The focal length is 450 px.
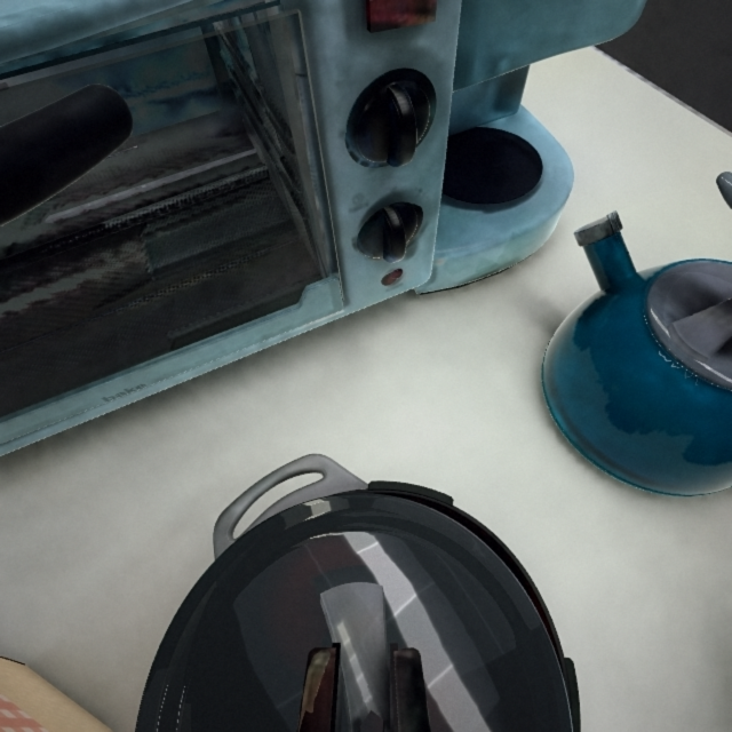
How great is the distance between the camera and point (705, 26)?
68.9 centimetres

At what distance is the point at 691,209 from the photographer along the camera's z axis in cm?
33.8

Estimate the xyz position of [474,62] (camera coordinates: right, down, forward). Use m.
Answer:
(0.042, -0.117, 0.175)

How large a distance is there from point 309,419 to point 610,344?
16.7 cm

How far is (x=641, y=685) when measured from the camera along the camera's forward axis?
7.93 inches

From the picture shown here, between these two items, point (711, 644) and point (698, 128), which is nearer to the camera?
point (711, 644)

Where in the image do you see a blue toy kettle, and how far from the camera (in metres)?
(671, 410), 0.202 metres

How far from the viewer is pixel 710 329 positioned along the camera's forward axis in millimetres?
191

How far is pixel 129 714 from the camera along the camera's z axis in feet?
0.67

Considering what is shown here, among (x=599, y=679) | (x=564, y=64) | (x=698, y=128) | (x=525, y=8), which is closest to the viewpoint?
(x=525, y=8)

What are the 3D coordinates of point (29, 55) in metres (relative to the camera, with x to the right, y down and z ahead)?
(-0.084, -0.078, 0.113)

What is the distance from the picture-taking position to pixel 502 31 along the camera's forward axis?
16.9 centimetres

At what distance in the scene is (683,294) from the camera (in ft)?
0.69

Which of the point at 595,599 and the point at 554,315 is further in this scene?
the point at 554,315

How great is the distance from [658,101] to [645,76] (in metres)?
0.53

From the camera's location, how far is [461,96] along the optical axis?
11.98 inches

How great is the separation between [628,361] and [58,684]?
0.31 metres
